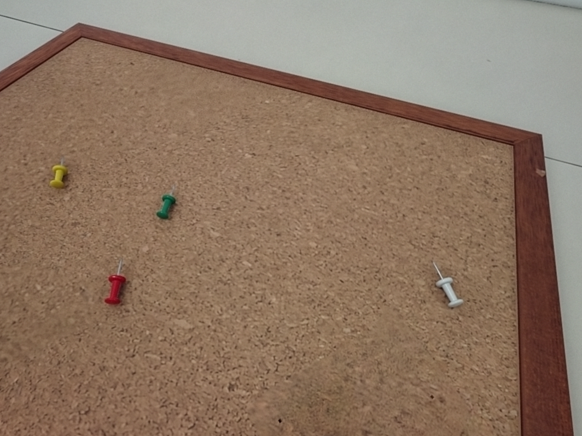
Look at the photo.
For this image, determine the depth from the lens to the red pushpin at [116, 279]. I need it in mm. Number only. 159
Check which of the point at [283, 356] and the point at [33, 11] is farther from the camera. point at [33, 11]
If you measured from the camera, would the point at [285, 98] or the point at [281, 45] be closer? point at [285, 98]
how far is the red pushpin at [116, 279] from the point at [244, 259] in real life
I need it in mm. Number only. 62
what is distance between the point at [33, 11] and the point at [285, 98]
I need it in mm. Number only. 312
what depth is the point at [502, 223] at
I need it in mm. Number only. 201
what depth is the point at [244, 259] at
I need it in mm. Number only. 177
